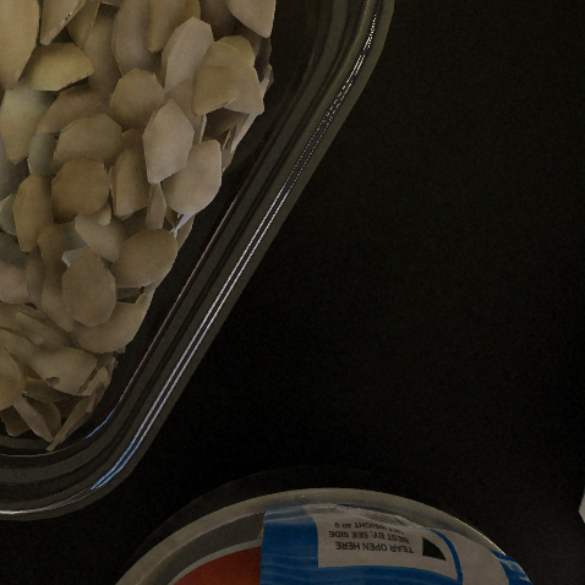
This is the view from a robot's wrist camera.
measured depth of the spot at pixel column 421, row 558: 82 mm
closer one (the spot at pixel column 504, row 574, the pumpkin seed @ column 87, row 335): the spot at pixel column 504, row 574
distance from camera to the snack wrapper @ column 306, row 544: 82 mm
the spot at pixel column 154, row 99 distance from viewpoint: 111 mm
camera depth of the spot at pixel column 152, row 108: 112 mm
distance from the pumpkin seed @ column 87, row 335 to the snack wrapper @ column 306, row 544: 66 mm
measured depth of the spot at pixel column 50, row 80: 111 mm
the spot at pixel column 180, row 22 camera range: 114 mm
